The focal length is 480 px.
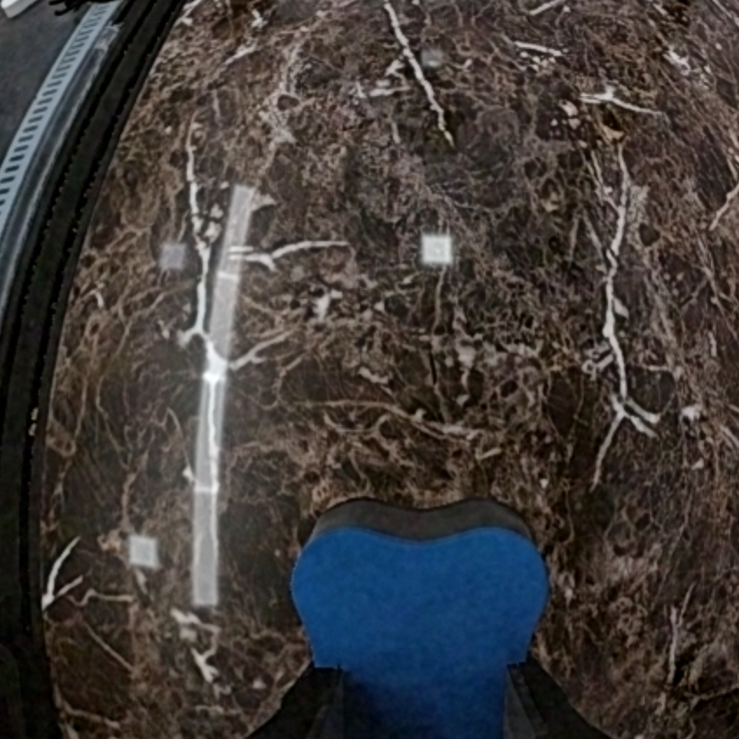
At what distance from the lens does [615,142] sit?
275mm

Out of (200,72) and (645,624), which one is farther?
(200,72)

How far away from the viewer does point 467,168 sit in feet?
0.893

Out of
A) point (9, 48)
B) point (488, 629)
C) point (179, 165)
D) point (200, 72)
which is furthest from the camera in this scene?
point (9, 48)

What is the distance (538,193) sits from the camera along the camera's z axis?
0.266 m

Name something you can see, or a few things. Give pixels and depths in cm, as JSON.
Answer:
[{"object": "blue eraser", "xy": [462, 621], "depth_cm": 6.6}]

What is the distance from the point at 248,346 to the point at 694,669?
0.315 meters

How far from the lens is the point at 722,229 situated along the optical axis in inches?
10.06

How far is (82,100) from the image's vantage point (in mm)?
311

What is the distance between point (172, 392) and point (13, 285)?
16.1cm

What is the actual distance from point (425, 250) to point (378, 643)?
22.4cm

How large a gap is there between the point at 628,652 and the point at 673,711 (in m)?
0.060

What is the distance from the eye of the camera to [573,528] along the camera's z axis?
21.9 centimetres

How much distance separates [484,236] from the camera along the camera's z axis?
26.0 centimetres

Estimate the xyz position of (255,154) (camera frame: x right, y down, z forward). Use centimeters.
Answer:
(-7.6, -13.7, 28.2)

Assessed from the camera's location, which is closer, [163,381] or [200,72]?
[163,381]

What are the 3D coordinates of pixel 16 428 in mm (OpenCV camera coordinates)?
(-224, 42, 246)

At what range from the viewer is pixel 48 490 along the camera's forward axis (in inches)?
9.29
